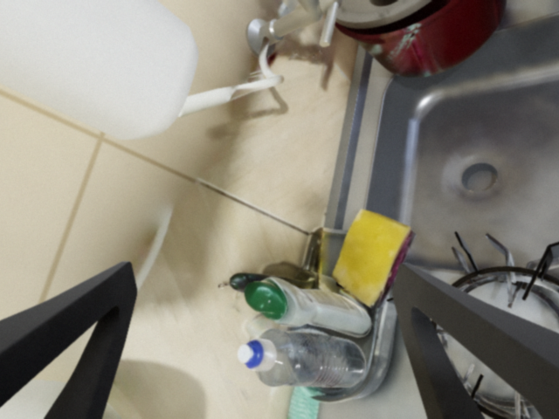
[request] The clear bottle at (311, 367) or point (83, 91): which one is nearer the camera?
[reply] Point (83, 91) is nearer.
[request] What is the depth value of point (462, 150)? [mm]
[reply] About 648 mm from the camera.
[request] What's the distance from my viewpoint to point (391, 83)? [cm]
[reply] Maybe 67.0 cm.
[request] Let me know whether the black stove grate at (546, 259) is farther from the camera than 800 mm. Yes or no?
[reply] No.
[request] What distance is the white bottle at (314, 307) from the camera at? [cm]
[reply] Maybe 38.9 cm.
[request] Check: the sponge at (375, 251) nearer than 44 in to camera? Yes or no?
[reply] Yes.
